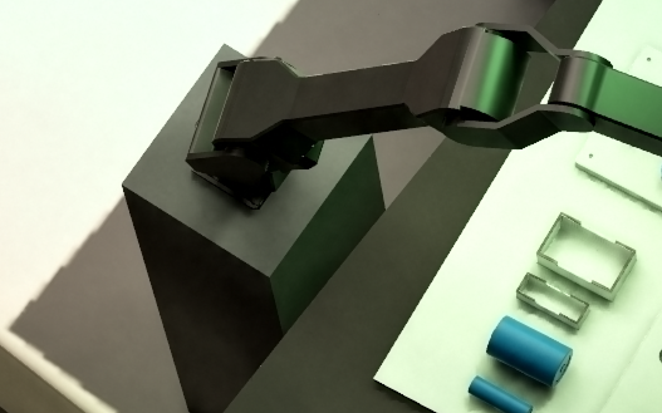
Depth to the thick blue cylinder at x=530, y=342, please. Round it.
Measured from the camera, the thick blue cylinder at x=530, y=342 is 4.4 metres away.
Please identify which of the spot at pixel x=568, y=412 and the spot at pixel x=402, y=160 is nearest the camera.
Comparing how far the spot at pixel x=568, y=412 and the spot at pixel x=402, y=160 are from the camera, the nearer is the spot at pixel x=568, y=412.
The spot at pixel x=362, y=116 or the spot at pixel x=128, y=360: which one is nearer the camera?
Depth-wise, of the spot at pixel x=362, y=116 and the spot at pixel x=128, y=360, the nearer is the spot at pixel x=362, y=116.
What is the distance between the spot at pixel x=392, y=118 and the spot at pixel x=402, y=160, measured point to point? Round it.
The segment joining the spot at pixel x=392, y=118 and the spot at pixel x=402, y=160 has a length of 0.8 metres.
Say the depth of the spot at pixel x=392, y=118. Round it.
Looking through the camera, the spot at pixel x=392, y=118 is about 4.3 metres away.
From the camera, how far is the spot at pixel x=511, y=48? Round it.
The spot at pixel x=511, y=48 appears at a camera distance of 4.2 metres.
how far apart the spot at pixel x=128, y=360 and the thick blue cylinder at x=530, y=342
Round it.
The direct distance between the spot at pixel x=128, y=360 and the thick blue cylinder at x=530, y=342 works out to 0.7 metres.
